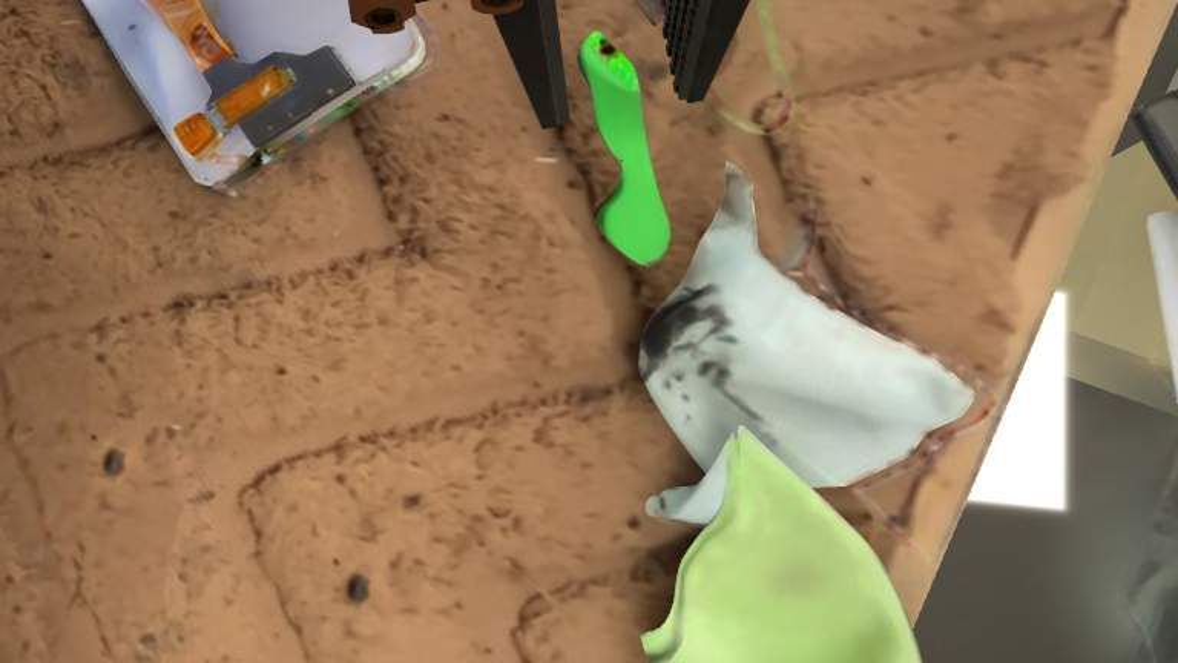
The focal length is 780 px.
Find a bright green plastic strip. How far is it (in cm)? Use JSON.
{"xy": [640, 238], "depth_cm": 21.4}
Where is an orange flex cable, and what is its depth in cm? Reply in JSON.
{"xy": [187, 20], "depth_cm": 22.2}
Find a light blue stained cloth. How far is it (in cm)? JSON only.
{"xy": [724, 367], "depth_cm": 19.0}
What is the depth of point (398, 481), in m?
0.212
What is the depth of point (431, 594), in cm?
20.8
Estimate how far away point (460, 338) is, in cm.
21.6
